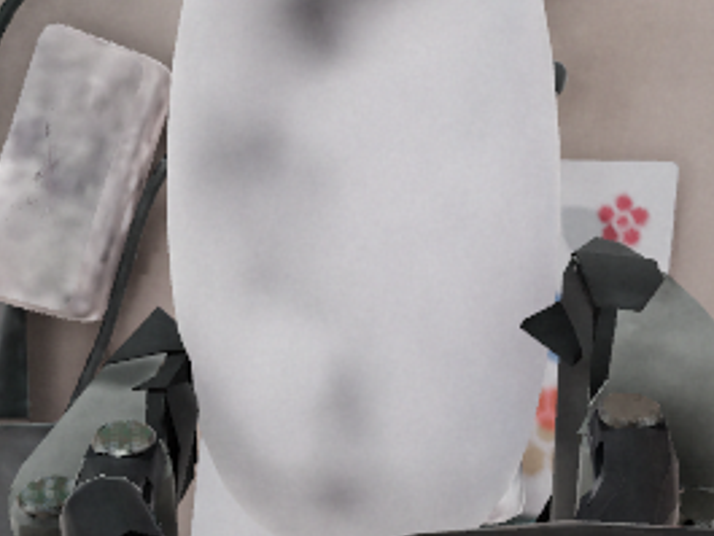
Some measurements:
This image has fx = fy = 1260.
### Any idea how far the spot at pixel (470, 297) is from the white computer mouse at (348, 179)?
About 0.024m, straight-line.

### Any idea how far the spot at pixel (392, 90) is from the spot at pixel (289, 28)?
About 0.016m, straight-line.

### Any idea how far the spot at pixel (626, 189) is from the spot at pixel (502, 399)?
About 0.181m, straight-line.

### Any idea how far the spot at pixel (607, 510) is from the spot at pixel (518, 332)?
About 0.051m, straight-line.

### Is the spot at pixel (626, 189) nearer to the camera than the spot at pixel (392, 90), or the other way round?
I'd say the spot at pixel (392, 90).

